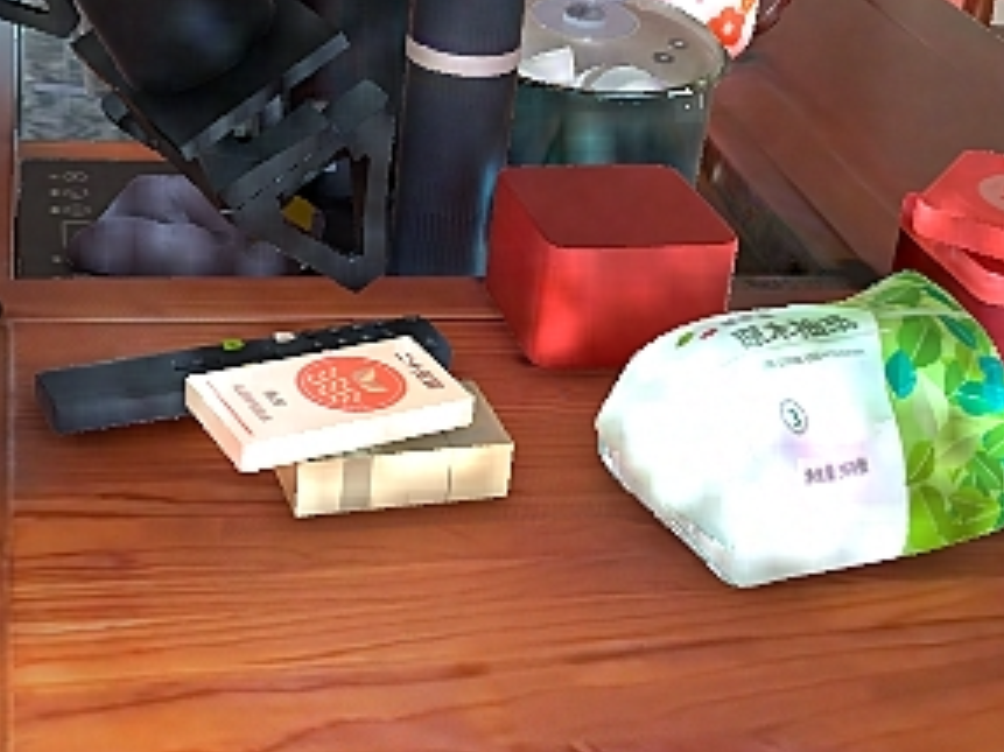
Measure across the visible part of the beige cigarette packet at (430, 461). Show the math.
Real span ≈ 8.1 cm
Endpoints: (317, 513), (503, 429)
Span in the image = √((503 - 317)² + (513 - 429)²) = 204 px
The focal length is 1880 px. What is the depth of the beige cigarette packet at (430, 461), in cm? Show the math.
Distance from the camera = focal length × real span / span in the image = 1880 × 8.1 / 204 = 74.6 cm
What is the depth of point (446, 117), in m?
0.925
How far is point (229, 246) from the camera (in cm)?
95.0
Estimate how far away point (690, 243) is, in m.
0.842
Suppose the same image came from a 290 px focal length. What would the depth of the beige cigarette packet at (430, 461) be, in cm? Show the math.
Distance from the camera = focal length × real span / span in the image = 290 × 8.1 / 204 = 11.5 cm
